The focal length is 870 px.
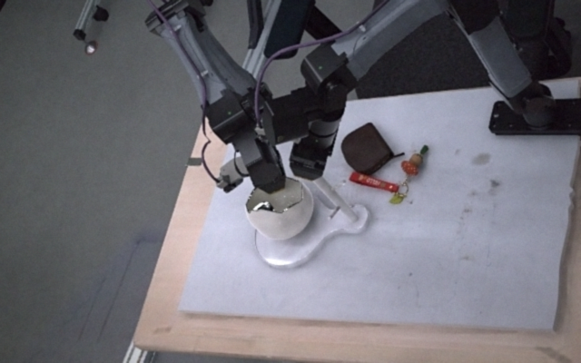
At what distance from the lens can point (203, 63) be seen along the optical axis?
1608 millimetres

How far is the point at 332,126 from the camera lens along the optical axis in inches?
54.92

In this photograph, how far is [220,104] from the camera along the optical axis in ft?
5.244

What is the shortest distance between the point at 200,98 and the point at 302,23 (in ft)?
1.753

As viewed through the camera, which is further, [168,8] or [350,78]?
[168,8]

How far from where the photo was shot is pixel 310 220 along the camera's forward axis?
178.3 centimetres

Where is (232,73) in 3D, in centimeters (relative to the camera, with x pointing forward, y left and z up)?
(180.1, 11.9, 22.2)

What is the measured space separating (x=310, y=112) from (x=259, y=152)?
245 mm

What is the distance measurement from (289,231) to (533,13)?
2.116 feet

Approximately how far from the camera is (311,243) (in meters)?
1.752

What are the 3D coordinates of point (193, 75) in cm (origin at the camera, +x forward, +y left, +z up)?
(161.2, 17.9, 19.5)

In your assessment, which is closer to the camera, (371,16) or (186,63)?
(371,16)

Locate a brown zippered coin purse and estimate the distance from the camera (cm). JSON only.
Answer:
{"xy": [369, 155], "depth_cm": 177.9}

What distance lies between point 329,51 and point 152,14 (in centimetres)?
45.5

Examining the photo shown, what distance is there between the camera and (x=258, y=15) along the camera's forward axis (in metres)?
3.080

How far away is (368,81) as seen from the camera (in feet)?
7.181

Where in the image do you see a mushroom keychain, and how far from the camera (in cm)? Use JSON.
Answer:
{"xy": [414, 164], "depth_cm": 171.7}

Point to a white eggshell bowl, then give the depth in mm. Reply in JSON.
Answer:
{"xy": [273, 212], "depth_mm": 1702}

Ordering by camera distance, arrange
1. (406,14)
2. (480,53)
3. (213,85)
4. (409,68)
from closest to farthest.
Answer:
1. (406,14)
2. (480,53)
3. (213,85)
4. (409,68)

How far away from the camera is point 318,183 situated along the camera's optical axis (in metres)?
1.607
